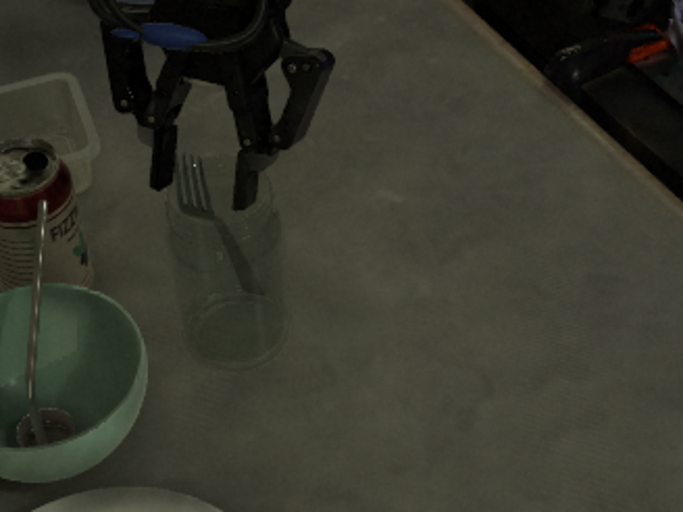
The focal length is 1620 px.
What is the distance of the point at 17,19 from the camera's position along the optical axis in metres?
1.360

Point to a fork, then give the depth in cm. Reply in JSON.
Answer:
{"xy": [209, 211], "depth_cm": 97.2}

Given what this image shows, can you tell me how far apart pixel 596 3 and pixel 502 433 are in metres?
0.465

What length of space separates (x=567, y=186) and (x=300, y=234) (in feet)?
0.652

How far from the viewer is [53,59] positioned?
1.321 m

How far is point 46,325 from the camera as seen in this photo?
3.494 ft

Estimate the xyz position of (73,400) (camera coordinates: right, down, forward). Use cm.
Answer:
(-17.6, 9.5, 106.4)

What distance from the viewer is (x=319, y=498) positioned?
1006mm

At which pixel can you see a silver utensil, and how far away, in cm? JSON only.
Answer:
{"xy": [44, 419], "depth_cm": 104.7}

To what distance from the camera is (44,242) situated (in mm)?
1013

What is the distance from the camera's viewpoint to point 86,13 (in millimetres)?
1362

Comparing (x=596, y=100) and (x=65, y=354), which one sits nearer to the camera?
(x=65, y=354)

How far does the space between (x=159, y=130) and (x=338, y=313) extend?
0.711ft

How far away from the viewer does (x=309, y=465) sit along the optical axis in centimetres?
102.4

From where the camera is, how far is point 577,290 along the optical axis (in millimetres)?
1118

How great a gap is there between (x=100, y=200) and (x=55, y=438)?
22.6cm

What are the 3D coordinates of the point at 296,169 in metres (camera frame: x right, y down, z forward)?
(-0.034, -0.065, 1.216)
